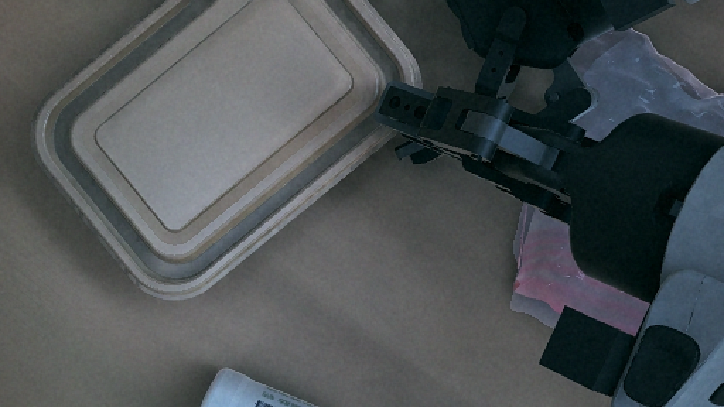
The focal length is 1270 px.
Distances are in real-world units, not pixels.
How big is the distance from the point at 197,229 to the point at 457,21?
7.13 inches

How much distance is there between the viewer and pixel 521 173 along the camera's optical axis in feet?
1.75

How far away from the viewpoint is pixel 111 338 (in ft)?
2.24

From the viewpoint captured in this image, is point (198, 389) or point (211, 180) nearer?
point (211, 180)

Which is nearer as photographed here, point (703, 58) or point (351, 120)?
point (351, 120)

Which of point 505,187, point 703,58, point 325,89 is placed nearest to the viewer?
point 505,187

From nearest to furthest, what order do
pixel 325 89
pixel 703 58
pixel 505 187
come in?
pixel 505 187
pixel 325 89
pixel 703 58

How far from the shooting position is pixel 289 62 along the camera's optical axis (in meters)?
0.62

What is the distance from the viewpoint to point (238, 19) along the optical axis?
0.62 meters

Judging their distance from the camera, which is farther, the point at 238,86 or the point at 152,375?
the point at 152,375

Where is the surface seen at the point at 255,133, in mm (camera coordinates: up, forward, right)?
(34, 623, -52)

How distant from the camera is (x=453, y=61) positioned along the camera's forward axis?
0.68 metres

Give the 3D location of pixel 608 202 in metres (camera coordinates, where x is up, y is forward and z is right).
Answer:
(0.000, 0.507, 0.098)

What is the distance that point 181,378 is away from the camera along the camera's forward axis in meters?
0.68

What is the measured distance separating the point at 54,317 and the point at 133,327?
0.04 metres

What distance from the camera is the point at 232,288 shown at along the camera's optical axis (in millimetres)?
681

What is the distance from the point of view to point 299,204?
2.044 ft

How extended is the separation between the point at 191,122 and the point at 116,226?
6.5 cm

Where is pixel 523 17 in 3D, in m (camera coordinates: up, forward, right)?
(0.090, 0.614, 0.078)

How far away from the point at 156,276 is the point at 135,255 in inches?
0.60

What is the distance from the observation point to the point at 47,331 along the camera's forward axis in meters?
0.68

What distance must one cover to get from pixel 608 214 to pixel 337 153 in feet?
0.56

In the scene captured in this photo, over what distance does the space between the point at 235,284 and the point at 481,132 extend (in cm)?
21.5
